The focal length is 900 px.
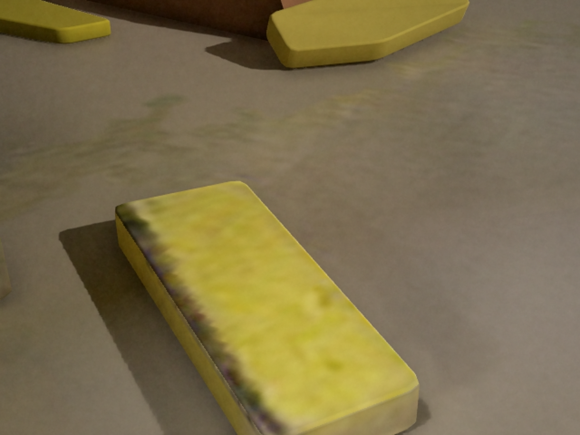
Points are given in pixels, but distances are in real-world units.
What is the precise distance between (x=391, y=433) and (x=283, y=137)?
15.1cm

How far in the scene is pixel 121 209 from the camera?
26.1 centimetres

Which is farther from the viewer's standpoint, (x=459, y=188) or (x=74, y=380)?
(x=459, y=188)

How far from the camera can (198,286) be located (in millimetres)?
229

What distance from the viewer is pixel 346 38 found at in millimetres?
377

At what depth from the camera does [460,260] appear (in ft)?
0.859

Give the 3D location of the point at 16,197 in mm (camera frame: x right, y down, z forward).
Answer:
(-89, -7, 293)

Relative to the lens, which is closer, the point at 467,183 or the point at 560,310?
the point at 560,310

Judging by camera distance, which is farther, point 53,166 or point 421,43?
point 421,43

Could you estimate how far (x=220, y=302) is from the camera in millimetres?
224

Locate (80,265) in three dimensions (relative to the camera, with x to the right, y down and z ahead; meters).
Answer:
(-0.060, 0.014, 0.260)

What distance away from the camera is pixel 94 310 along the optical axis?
9.54 inches

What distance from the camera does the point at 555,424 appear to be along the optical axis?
206 mm

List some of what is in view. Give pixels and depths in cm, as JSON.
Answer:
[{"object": "yellow slice", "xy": [210, 253], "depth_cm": 24.2}]

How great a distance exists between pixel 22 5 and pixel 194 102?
130 mm

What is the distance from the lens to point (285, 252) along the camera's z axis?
0.795 ft

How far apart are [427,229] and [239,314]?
81 mm

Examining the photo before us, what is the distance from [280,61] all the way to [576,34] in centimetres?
14.2
